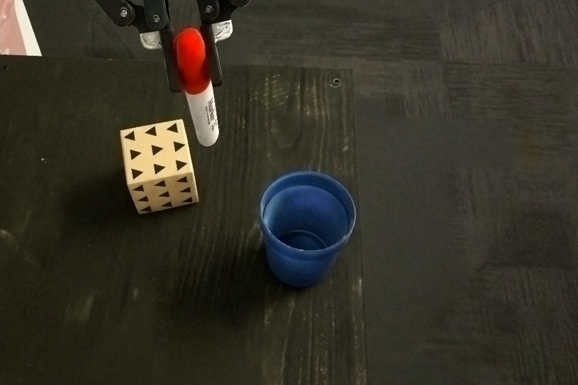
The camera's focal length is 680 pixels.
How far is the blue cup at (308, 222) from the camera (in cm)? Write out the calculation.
Real size ≈ 9.6 cm
Edges: (298, 171), (320, 280)
Apparent size = √((320 − 298)² + (280 − 171)²) = 111 px
Distance from the camera = focal length × real size ÷ apparent size = 680 × 9.6 ÷ 111 = 58.8 cm
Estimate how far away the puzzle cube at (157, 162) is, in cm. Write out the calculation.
Real size ≈ 7.8 cm
Edges: (150, 124), (166, 208)
Apparent size = √((166 − 150)² + (208 − 124)²) = 86 px
Distance from the camera = focal length × real size ÷ apparent size = 680 × 7.8 ÷ 86 = 61.7 cm
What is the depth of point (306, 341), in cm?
55.7
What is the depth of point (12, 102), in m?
0.689
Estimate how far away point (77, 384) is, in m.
0.535
